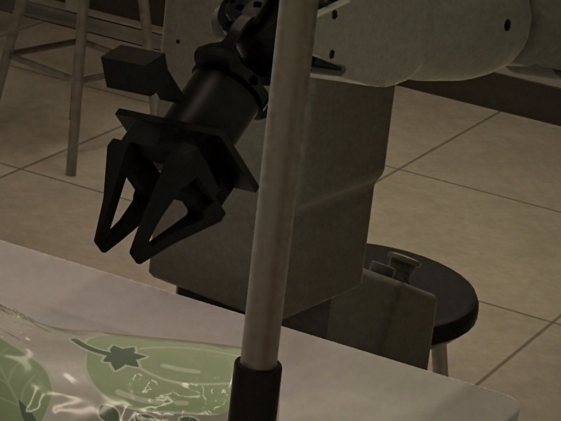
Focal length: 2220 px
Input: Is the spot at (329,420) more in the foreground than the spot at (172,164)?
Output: no
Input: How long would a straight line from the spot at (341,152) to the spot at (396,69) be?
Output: 0.39 m
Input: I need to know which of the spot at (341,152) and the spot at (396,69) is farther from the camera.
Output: the spot at (341,152)
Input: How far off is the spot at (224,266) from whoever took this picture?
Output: 2.18 m
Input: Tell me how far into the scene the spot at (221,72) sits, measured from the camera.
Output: 1.64 m
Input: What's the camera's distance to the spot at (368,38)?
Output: 1.72 m
